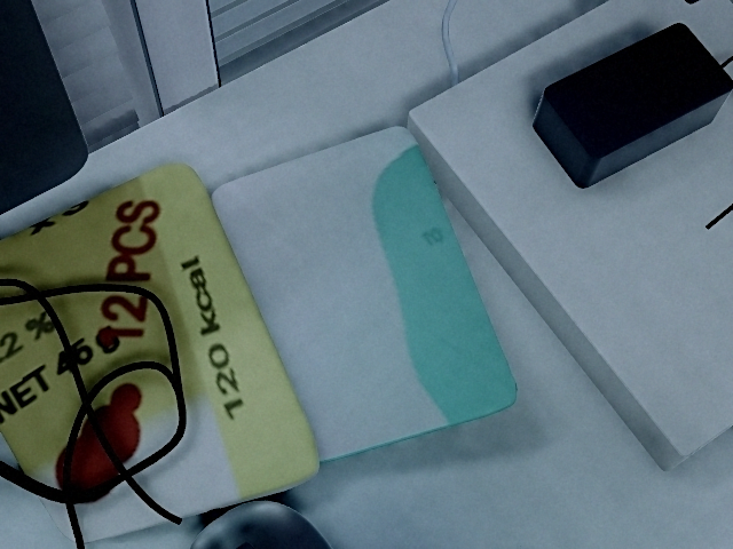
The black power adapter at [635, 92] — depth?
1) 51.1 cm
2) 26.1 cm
1

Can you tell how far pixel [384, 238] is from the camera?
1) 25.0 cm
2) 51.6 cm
2

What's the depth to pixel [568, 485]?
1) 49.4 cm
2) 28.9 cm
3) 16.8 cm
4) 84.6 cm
1

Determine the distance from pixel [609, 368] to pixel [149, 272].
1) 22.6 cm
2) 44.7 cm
1

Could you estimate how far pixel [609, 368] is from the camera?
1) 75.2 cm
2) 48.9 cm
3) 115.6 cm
2

